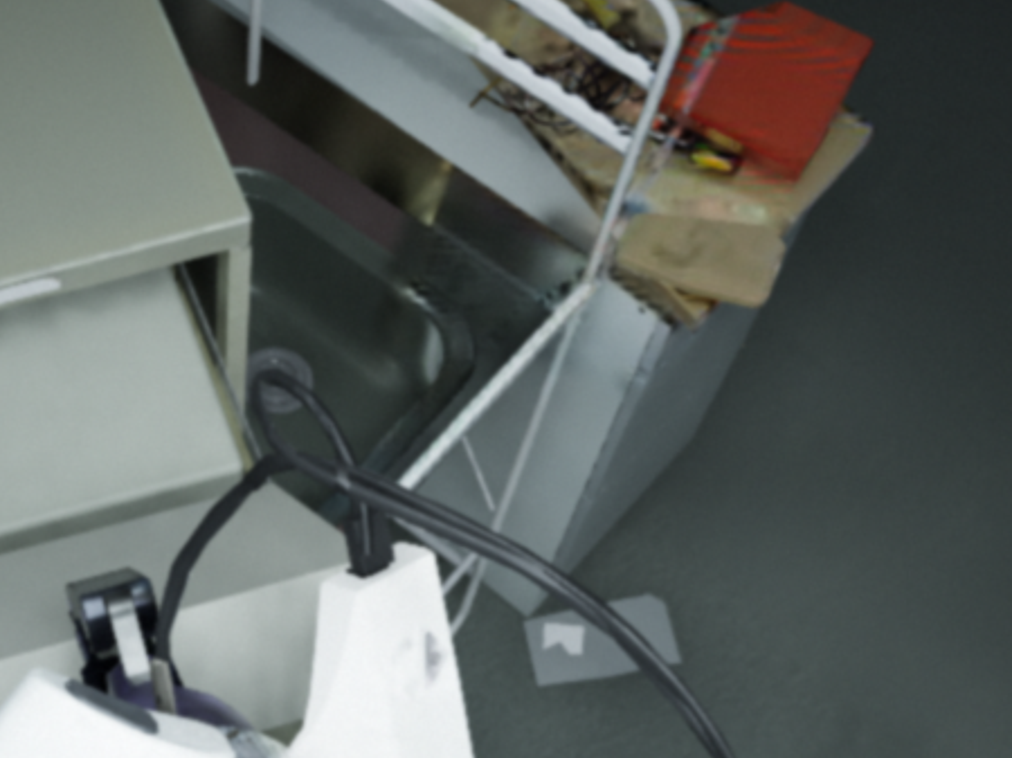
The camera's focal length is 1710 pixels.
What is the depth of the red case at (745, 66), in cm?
207.6
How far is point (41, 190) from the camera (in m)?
1.00
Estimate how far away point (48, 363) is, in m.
1.06
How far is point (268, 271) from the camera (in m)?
2.08
